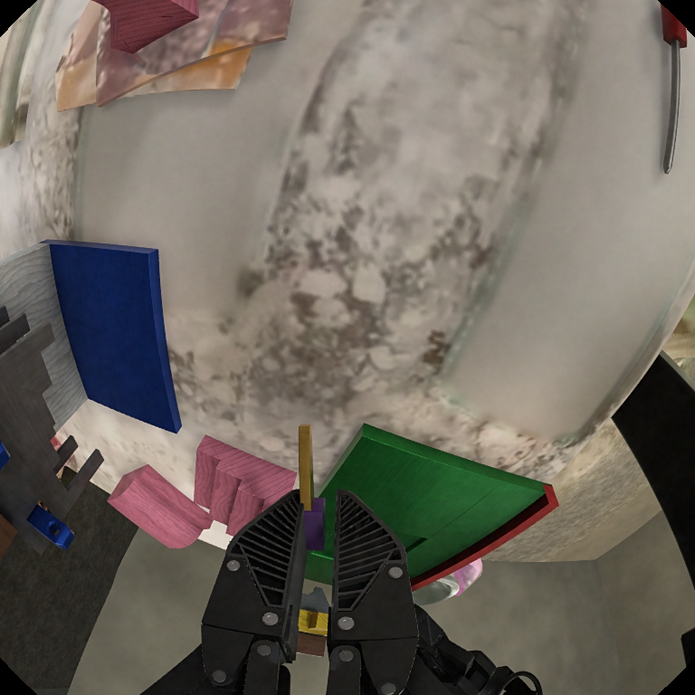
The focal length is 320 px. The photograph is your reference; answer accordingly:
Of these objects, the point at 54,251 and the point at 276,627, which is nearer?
the point at 276,627

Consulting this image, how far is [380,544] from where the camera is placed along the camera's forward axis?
10.0 centimetres

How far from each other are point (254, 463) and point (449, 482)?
133 mm

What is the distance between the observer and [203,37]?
81 millimetres

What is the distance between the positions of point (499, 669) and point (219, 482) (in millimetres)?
396

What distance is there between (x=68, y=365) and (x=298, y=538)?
8.34 inches

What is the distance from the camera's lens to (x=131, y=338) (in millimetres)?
162

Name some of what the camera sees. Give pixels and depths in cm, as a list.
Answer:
- ovolo moulding length (178, 515): 26.0 cm

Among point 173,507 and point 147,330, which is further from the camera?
point 173,507

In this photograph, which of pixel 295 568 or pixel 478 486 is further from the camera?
pixel 478 486

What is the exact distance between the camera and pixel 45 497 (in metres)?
0.096

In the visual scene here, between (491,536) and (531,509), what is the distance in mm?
48

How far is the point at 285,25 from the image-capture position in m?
0.079

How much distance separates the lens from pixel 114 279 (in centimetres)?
14.3

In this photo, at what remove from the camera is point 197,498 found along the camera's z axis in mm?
236

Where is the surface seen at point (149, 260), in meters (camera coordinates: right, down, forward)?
(-0.099, -0.044, 0.136)

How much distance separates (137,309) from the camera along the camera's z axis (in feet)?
0.497

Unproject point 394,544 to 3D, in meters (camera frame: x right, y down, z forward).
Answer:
(0.016, 0.069, 0.098)
